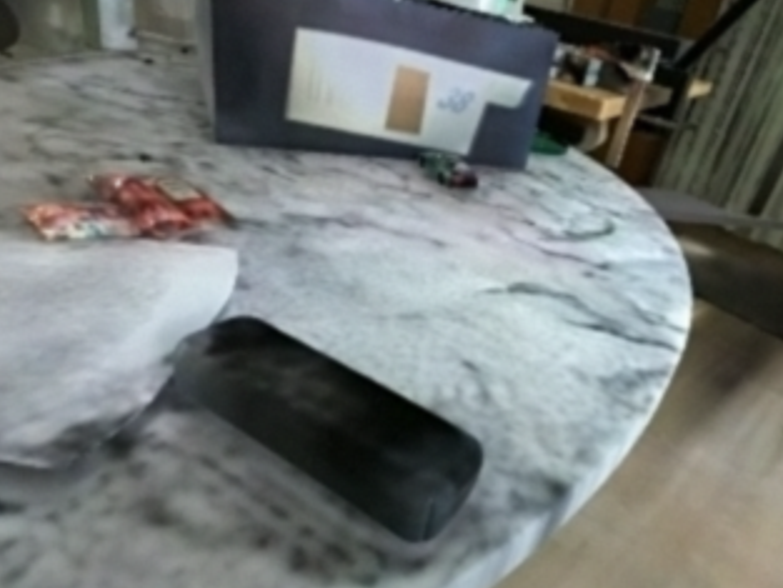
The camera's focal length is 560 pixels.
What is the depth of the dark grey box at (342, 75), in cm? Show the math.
Actual span ≈ 27.5 cm
Opposite edges: (197, 40), (537, 122)
Span in the image = √((537 - 197)² + (122 - 40)²) = 350 px
Depth = focal length · actual span / span in the image = 560 · 27.5 / 350 = 44.0 cm
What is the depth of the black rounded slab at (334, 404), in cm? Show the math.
Actual span ≈ 3.6 cm
Opposite edges: (294, 465), (357, 370)
Span in the image = √((357 - 294)² + (465 - 370)²) = 114 px
Depth = focal length · actual span / span in the image = 560 · 3.6 / 114 = 17.7 cm
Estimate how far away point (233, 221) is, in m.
0.305
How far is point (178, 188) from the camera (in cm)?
31.3
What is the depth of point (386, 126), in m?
0.452
